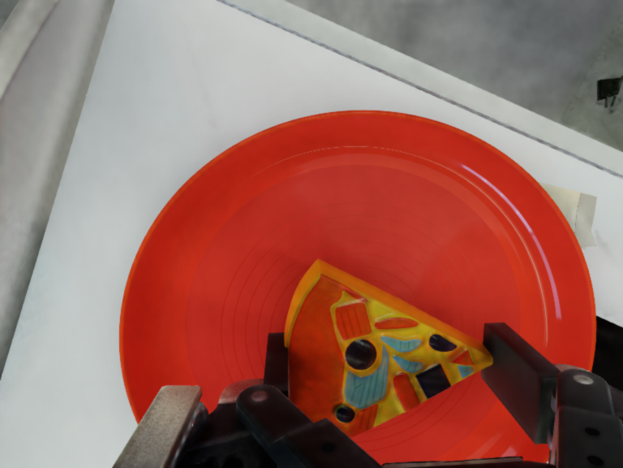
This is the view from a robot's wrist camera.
which one is more distant pixel 503,161 or pixel 5,299
pixel 5,299

How much more depth does pixel 326,120 have than pixel 182,431 in inches? Number only.
2.5

Which of these is closer to the viewer: the toy pizza slice @ 383,361 or pixel 343,238?
toy pizza slice @ 383,361

Taking 10 inches as the threshold, is pixel 435,370 beyond it from the camera? Reply YES or NO.
NO.

